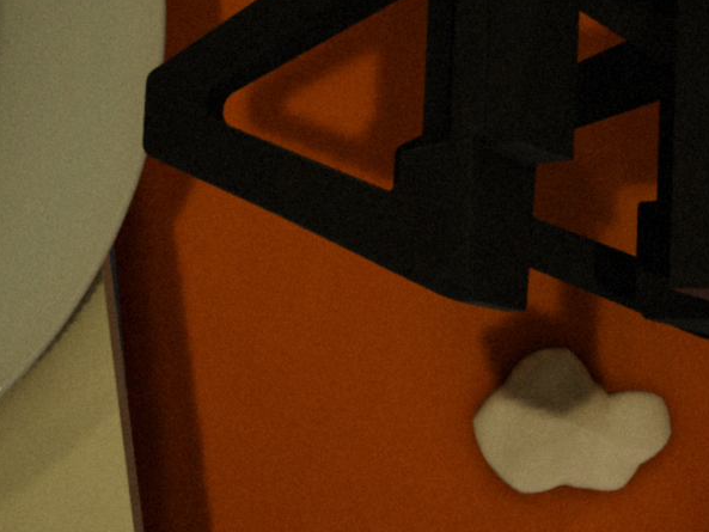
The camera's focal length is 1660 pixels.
What's the 3D distance the crumpled white tissue at x=555, y=436 to the spot at pixel x=405, y=207?
(1) 48.6 cm
(2) 26.3 cm
(3) 14.3 cm
Answer: (1)
i need the depth for the crumpled white tissue at x=555, y=436
(1) 70.7 cm
(2) 216.4 cm
(3) 40.4 cm
(4) 123.7 cm
Answer: (1)
Distance to the spot at pixel x=337, y=92 exceeds distance to the spot at pixel x=7, y=236 by how much?
(1) 17.1 cm
(2) 31.3 cm
Answer: (2)
What's the camera's distance to the spot at pixel x=159, y=353?
(1) 72.9 cm
(2) 50.8 cm
Answer: (1)
